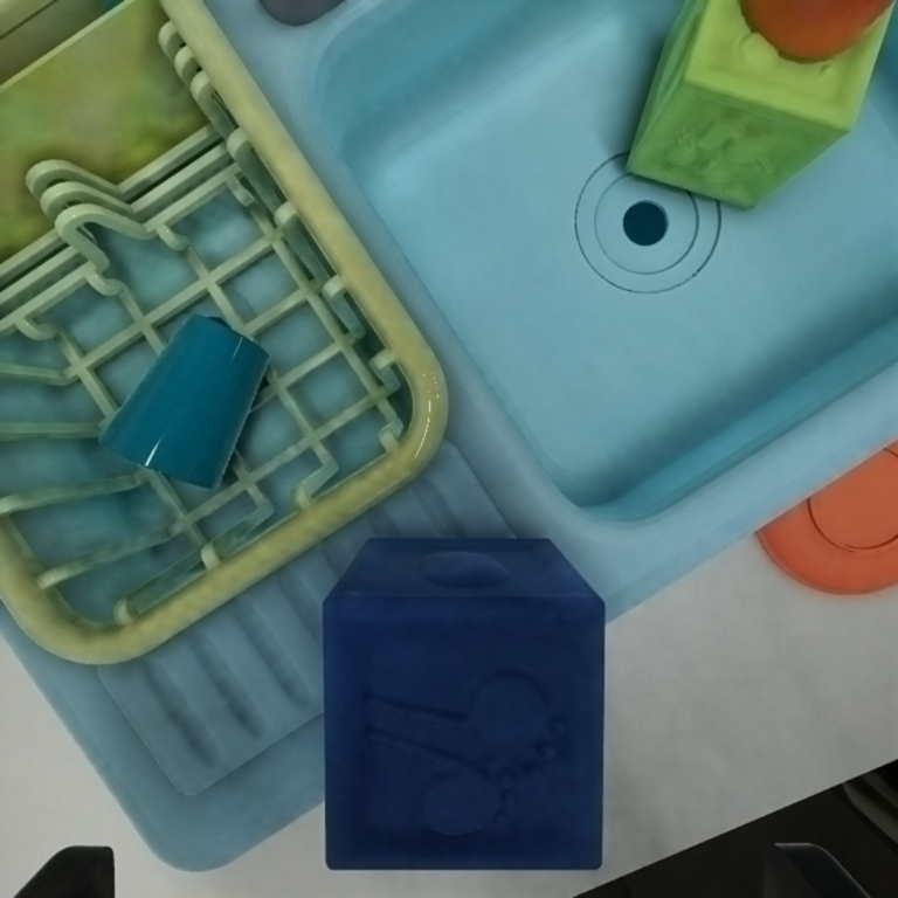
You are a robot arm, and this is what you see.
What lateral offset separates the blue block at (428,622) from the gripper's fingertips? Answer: Left by 3 mm.
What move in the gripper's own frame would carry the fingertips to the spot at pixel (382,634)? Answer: Left by 12 mm, up by 24 mm, forward by 20 mm.
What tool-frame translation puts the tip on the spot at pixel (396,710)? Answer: Left by 9 mm, up by 10 mm, forward by 19 mm.
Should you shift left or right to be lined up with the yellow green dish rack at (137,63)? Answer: Left.
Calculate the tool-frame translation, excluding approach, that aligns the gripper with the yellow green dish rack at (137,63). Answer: Left by 94 mm, up by 175 mm.
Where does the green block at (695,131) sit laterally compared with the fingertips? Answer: Right by 85 mm.
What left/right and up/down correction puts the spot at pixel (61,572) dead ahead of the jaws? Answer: Left by 112 mm, up by 22 mm.
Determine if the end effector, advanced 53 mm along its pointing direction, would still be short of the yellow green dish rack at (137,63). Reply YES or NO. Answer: YES.
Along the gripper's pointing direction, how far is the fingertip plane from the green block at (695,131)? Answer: 101 mm.
